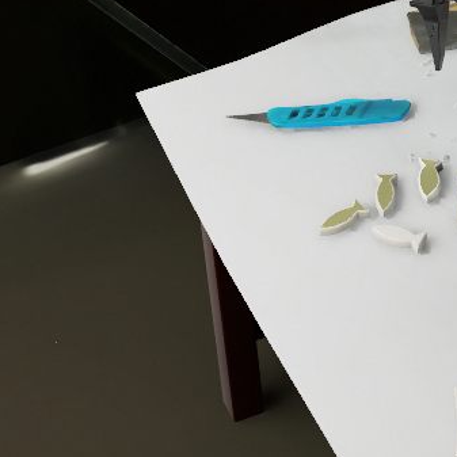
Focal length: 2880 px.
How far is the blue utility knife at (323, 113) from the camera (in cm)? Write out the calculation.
Actual size ≈ 19.0 cm
Endpoints: (233, 118), (410, 109)
Apparent size = √((410 − 233)² + (118 − 109)²) = 177 px
Distance from the camera = focal length × actual size ÷ apparent size = 2880 × 19.0 ÷ 177 = 309.2 cm
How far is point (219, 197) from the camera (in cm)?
303.1
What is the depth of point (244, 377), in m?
3.440
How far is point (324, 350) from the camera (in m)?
2.868
